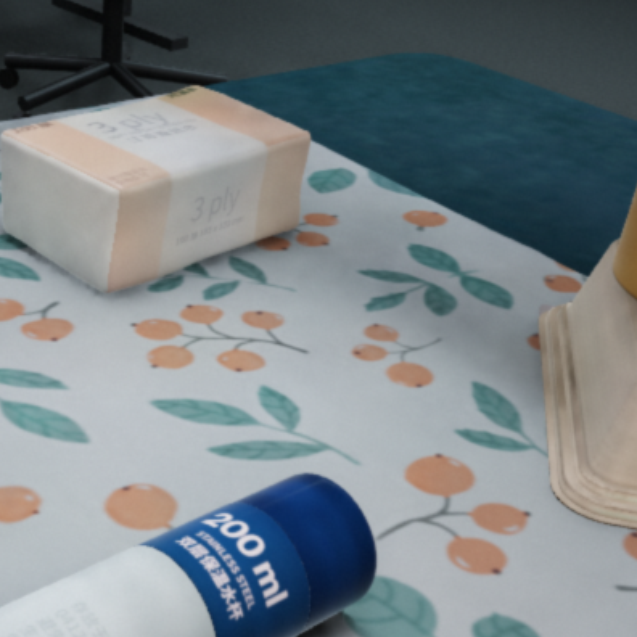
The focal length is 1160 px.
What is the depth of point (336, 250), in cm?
63.6
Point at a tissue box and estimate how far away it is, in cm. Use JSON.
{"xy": [116, 230], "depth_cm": 55.1}
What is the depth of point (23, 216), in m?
0.600
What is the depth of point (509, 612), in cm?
39.9
